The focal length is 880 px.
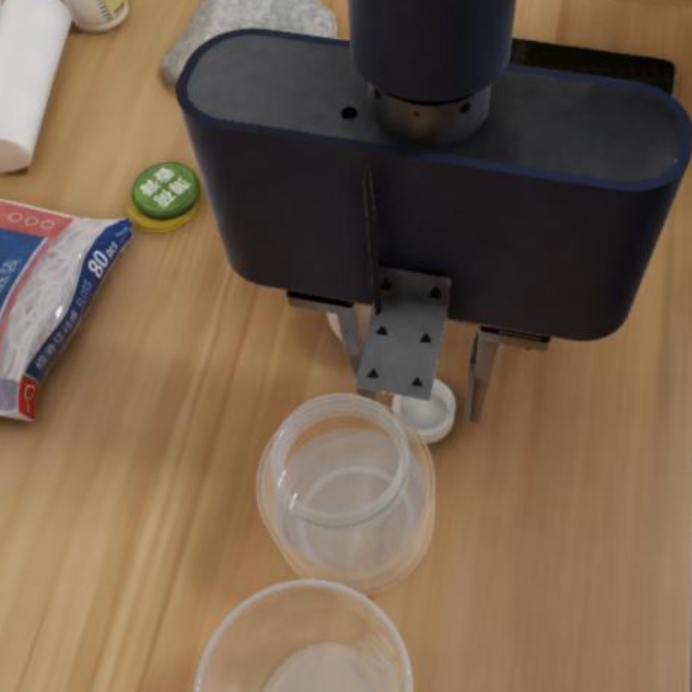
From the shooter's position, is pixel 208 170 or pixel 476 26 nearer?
pixel 476 26

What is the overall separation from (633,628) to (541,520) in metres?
0.06

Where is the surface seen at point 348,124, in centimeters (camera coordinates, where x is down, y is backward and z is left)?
(-6.8, -27.1, -0.1)

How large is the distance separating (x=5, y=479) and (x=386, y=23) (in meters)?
0.33

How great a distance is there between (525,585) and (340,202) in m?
0.21

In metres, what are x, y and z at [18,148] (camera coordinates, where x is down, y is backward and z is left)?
(-0.115, -0.529, 0.190)

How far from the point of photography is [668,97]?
27.1 cm

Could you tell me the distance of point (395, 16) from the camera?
22.5 cm

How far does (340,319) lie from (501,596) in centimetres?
15.2

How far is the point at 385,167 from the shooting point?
26.9 cm

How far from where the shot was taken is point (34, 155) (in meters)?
0.56

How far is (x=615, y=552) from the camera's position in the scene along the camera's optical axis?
0.41 metres

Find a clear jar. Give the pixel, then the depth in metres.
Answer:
(373,514), 0.342 metres

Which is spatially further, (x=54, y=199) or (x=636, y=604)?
(x=54, y=199)

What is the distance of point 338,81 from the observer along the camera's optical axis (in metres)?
0.28

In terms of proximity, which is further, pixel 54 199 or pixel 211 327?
pixel 54 199

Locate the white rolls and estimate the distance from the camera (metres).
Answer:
[26,60], 0.553 metres

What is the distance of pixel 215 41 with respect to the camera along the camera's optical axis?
29.6 cm

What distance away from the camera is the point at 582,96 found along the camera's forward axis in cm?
27.3
